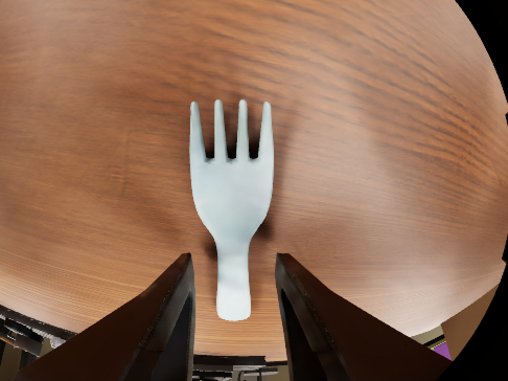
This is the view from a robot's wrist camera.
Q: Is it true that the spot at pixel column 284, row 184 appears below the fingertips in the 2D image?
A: No.
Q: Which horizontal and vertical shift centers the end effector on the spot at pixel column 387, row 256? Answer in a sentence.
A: Lining the jaws up with the spot at pixel column 387, row 256 requires a translation of 8.6 centimetres right and 1.7 centimetres down.
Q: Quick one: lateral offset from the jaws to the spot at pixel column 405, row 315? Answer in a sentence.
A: The lateral offset of the spot at pixel column 405, row 315 from the gripper fingertips is 20.4 centimetres right.
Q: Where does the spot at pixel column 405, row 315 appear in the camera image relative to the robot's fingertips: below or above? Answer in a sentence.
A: The spot at pixel column 405, row 315 appears below the robot's fingertips in the camera image.
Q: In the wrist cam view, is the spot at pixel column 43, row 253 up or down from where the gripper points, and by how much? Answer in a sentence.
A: To line the gripper up with the spot at pixel column 43, row 253 in its own frame, it must move 1.5 centimetres down.
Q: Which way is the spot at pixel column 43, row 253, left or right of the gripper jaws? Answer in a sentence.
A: To line up with the spot at pixel column 43, row 253, the gripper must shift left.
